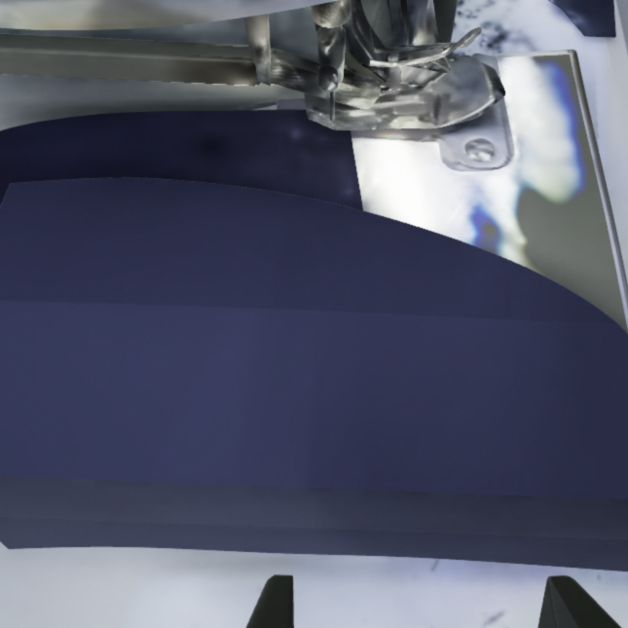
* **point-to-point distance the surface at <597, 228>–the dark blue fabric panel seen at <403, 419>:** 7.2 centimetres
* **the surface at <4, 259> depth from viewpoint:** 20.9 centimetres
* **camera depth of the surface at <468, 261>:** 21.0 centimetres
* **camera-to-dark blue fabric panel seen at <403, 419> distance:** 19.3 centimetres
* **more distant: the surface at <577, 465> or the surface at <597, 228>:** The surface at <597, 228>
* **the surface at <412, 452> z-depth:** 19.0 centimetres
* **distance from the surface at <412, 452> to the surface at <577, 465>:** 3.5 centimetres
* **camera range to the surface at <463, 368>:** 19.7 centimetres
